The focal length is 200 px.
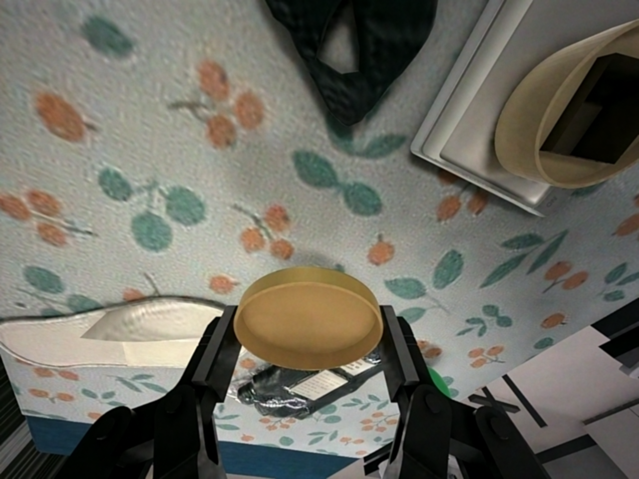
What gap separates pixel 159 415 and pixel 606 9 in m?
0.257

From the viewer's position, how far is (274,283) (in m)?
0.084

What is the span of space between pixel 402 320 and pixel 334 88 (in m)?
0.124

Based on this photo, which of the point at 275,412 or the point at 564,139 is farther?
the point at 275,412

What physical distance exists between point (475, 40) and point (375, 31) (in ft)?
0.188

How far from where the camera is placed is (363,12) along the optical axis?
0.307ft

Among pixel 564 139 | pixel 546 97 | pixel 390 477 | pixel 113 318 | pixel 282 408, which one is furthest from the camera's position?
pixel 282 408

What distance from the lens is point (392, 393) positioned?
86mm

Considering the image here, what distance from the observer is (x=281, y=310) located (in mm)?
104

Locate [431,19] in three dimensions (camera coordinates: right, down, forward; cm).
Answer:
(5.0, -9.8, 9.0)

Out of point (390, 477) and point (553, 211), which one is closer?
point (390, 477)

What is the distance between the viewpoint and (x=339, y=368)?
0.745ft

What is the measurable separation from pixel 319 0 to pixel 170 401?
0.549 feet

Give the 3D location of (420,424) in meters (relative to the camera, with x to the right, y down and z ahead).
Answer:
(0.033, 0.060, 0.065)

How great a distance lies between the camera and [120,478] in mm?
68

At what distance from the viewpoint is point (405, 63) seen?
96 millimetres

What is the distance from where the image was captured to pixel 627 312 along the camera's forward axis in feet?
0.813
